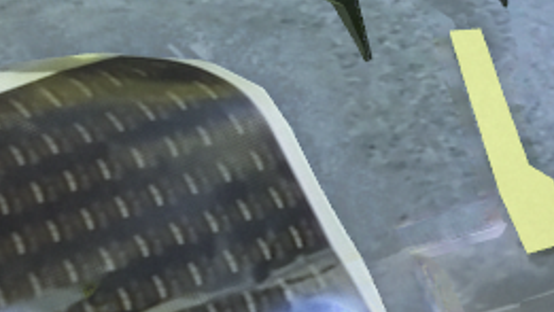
[request] I'd like the distance from the camera to point (x=160, y=62).
A. 105.7 cm
B. 50.9 cm
C. 455.9 cm
D. 219.5 cm
[reply] A
[request] How much distance separates the camera from the yellow strip at (x=529, y=189)?
A. 181.0 cm
B. 98.7 cm
C. 331.8 cm
[reply] B
[request] Depth reading at point (x=13, y=236)?
A. 25.7 cm
B. 50.2 cm
C. 191.6 cm
D. 98.1 cm
[reply] D
[request] Can you tell how far point (x=406, y=183) is from the camera?
A. 41.6 cm
B. 99.7 cm
C. 64.4 cm
[reply] B
[request] Can you measure the yellow strip at (x=529, y=189) to point (x=62, y=109)?
A. 16.3 cm
B. 9.9 cm
C. 27.0 cm
[reply] C
[request] Would point (x=247, y=215) be more than 140 cm from the camera in this shot?
A. No
B. Yes
[reply] A
